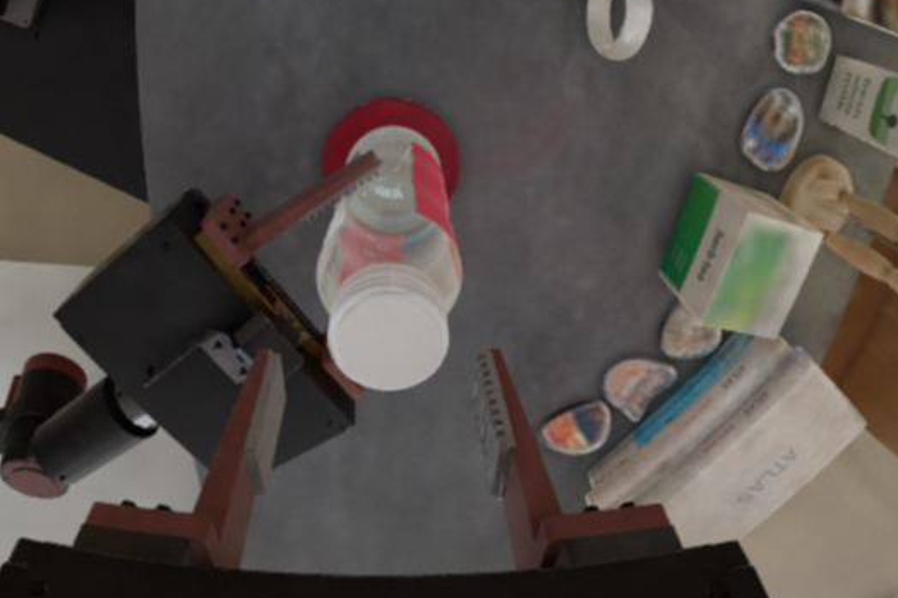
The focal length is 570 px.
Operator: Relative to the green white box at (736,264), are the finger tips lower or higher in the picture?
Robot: lower
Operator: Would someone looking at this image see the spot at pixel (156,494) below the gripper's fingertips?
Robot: yes
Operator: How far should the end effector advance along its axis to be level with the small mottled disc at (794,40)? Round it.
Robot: ~21 centimetres
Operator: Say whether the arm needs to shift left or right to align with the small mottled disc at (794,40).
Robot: right
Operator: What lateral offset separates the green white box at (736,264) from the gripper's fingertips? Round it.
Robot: right 22 centimetres
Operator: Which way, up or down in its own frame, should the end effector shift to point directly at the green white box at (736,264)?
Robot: down
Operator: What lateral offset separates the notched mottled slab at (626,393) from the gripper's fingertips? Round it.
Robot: right 20 centimetres
